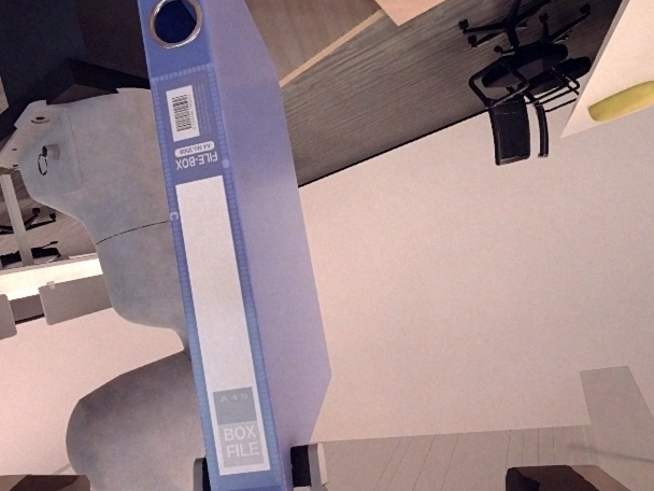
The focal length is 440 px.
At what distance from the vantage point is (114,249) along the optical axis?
0.429m

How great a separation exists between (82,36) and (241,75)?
0.232 m

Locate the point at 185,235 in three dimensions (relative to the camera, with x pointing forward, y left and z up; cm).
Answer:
(20.6, 6.8, 0.5)

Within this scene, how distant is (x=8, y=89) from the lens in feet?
1.465

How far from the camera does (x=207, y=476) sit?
217mm

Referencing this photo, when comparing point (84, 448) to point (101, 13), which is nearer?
point (84, 448)

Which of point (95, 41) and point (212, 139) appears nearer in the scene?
point (212, 139)

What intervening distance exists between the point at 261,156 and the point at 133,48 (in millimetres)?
273

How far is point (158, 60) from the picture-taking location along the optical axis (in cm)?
21.2

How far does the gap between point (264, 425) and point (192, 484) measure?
326 mm

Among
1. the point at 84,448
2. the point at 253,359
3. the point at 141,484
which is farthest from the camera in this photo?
the point at 141,484

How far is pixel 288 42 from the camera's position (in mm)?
616

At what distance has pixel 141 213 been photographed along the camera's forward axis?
0.431 meters

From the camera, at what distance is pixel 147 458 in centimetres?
40.0

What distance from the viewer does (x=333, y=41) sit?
0.574 meters

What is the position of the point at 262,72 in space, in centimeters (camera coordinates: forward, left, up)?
(35.3, 5.3, 14.2)

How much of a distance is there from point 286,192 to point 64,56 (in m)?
0.264
